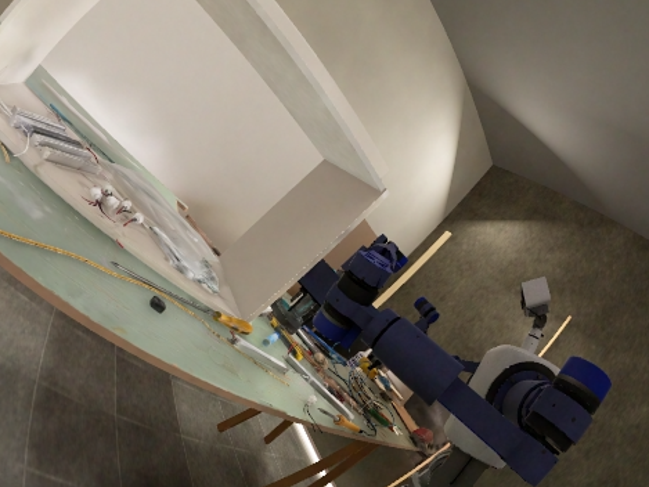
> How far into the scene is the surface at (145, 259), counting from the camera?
About 53.7 centimetres.
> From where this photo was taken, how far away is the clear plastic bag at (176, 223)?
About 68.6 centimetres.
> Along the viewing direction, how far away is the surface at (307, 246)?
About 76.0 centimetres.
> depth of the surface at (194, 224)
About 99.7 centimetres.
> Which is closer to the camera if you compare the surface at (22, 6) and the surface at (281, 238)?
The surface at (22, 6).
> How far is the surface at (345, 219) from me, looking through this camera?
About 74.8 centimetres.
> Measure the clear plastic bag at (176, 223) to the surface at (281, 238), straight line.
About 27.3 centimetres.
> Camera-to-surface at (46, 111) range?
About 48.7 centimetres.
